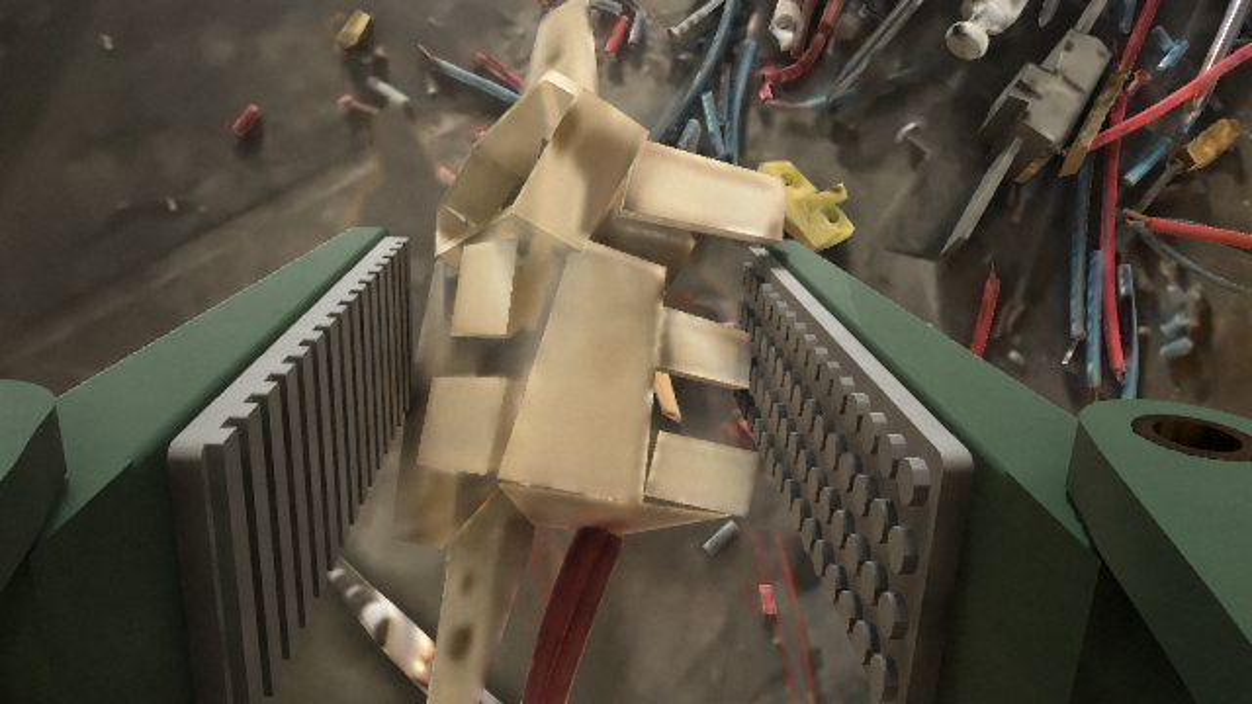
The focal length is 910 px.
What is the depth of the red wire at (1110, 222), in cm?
27.7
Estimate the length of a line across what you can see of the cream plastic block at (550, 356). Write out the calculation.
Physical size ≈ 4.4 cm
Edge pixels: (419, 342), (749, 378)
Size in the image = sqrt((749 - 419)^2 + (378 - 342)^2) = 332 px
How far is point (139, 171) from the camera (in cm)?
28.2
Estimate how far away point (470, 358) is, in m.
0.112
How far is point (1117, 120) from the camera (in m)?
0.274
